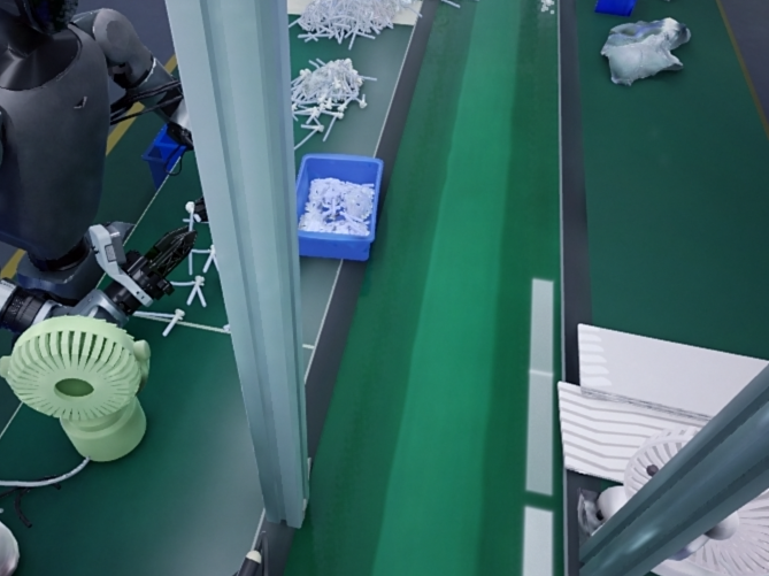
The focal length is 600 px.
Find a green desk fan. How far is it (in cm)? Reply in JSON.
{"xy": [87, 379], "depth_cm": 62.8}
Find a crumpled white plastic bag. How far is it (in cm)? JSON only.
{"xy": [625, 52], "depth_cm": 128.9}
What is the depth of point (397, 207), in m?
1.036
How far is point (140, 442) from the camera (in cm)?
75.1
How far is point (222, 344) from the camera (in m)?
0.847
